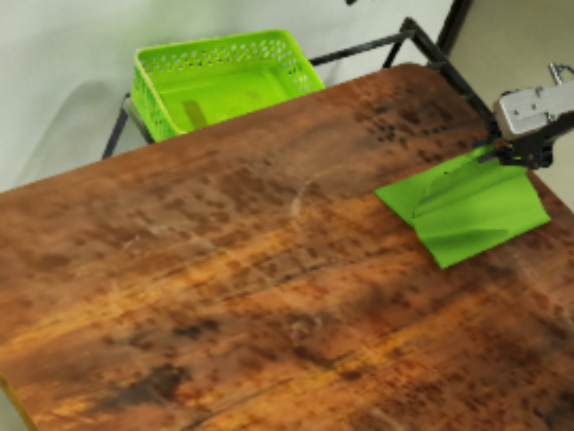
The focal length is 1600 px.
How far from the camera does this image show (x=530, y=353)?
1.716 meters

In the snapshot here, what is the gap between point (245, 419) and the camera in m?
1.562

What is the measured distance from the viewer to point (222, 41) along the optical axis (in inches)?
91.40

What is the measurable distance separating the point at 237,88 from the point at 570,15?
4.123 feet

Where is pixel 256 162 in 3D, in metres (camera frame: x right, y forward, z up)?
(-0.035, 1.805, 0.060)

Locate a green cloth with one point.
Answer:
[460,207]

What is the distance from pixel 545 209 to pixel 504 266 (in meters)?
0.119

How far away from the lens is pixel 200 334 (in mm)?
1618

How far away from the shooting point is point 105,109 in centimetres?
242.4

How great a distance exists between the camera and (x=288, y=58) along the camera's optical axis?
2381 millimetres

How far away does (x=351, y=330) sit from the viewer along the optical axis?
1.673 m

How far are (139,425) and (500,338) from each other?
42.0 centimetres

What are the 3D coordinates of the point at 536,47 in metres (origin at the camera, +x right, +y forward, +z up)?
(0.515, 3.302, 0.346)

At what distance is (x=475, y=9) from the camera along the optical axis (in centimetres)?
333.8
